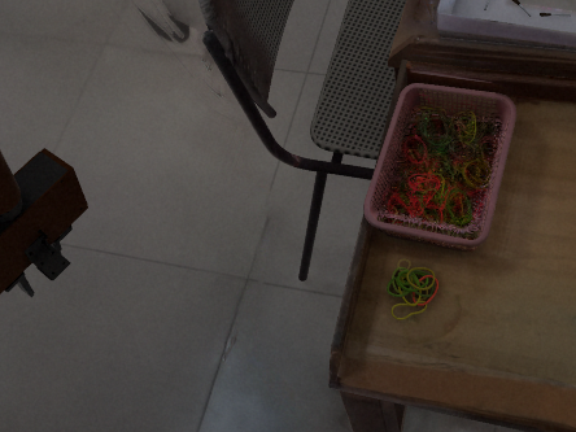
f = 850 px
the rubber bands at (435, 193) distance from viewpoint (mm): 1117
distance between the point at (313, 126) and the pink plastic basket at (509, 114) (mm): 459
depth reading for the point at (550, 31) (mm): 1162
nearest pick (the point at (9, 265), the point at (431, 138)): point at (9, 265)
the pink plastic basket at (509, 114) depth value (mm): 1126
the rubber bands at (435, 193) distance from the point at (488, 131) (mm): 127
